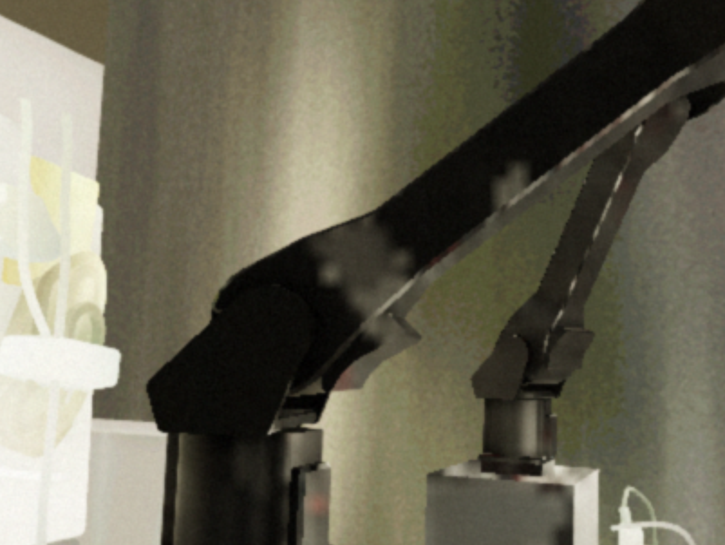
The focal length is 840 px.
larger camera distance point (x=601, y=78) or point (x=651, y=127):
point (x=651, y=127)
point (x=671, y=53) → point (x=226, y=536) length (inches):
10.8
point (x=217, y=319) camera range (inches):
13.8
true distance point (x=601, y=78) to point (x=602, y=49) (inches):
0.5
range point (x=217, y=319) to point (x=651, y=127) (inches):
20.9
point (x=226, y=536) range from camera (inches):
13.8
